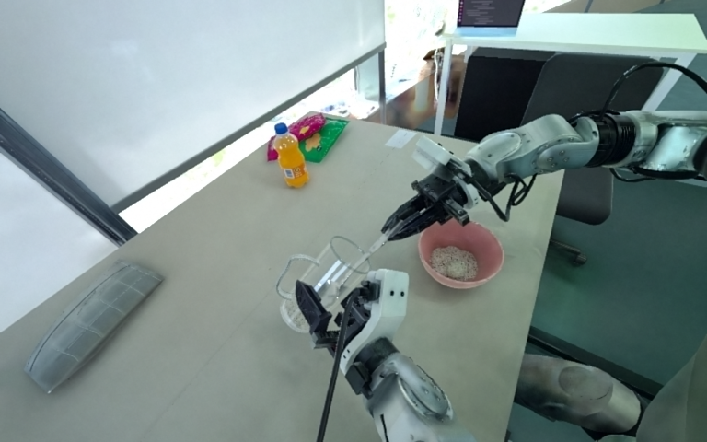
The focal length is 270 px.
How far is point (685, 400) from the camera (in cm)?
19.8
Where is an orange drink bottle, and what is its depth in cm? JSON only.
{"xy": [293, 177], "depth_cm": 65.6}
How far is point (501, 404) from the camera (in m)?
0.345
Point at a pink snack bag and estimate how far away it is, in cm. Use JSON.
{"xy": [303, 131], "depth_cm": 79.2}
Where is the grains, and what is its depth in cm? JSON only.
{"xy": [445, 255], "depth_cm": 48.4}
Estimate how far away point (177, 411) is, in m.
0.378
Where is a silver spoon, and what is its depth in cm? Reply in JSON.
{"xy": [366, 254], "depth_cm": 35.5}
